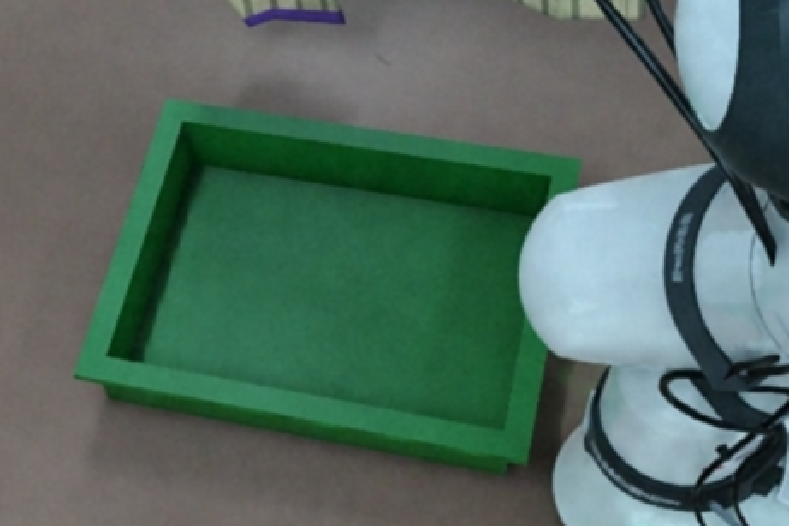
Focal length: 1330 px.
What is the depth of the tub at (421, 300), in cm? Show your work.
Real span ≈ 28.4 cm
Edge pixels: (297, 434), (353, 125)
Apparent span = sqrt((353 - 297)^2 + (434 - 125)^2) = 314 px
Distance from the camera = focal length * real span / apparent span = 1330 * 28.4 / 314 = 120.3 cm
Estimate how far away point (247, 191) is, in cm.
123.5
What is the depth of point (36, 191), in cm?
126.4
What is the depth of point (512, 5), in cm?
130.1
